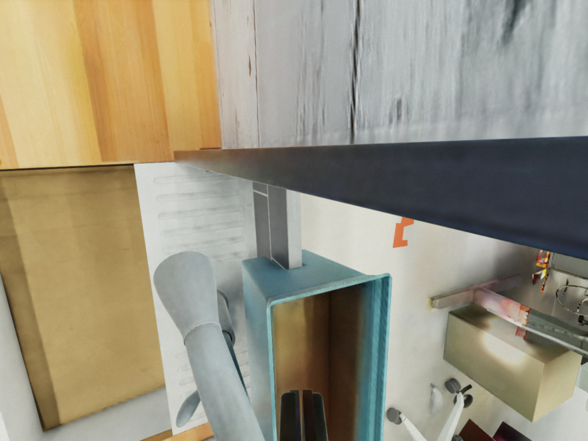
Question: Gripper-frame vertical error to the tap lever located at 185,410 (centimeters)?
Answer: It's 11.5 centimeters down in the gripper's frame.

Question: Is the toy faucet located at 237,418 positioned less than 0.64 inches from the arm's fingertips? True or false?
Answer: false

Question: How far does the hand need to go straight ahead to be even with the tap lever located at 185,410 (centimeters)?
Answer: The tap lever located at 185,410: 12.7 centimeters.

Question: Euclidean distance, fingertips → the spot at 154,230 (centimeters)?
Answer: It's 24.6 centimeters.

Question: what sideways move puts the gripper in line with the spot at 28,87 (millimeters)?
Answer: Around 218 millimeters left.

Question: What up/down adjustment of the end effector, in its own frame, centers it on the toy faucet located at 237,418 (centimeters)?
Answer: It's 1.6 centimeters down in the gripper's frame.

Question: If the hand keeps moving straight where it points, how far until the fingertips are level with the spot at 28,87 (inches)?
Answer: About 6.2 inches, forward only.

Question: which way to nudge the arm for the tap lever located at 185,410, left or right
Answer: Left!

